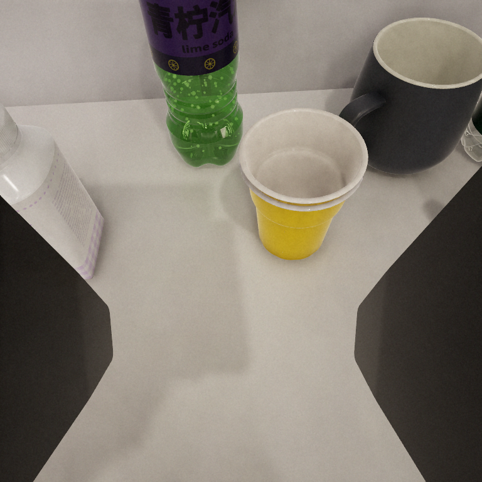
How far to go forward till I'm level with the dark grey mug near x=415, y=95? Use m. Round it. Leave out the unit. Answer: 0.21
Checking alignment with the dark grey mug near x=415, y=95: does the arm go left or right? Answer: right
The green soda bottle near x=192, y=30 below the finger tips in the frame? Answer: no
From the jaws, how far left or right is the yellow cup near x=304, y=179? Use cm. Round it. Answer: right by 5
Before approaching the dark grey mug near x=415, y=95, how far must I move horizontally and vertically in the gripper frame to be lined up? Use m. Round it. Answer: right by 0.12, up by 0.07
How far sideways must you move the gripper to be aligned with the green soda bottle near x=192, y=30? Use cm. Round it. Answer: left by 3
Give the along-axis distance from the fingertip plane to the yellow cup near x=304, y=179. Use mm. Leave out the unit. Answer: 220
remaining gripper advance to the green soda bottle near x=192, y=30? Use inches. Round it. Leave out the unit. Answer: 7
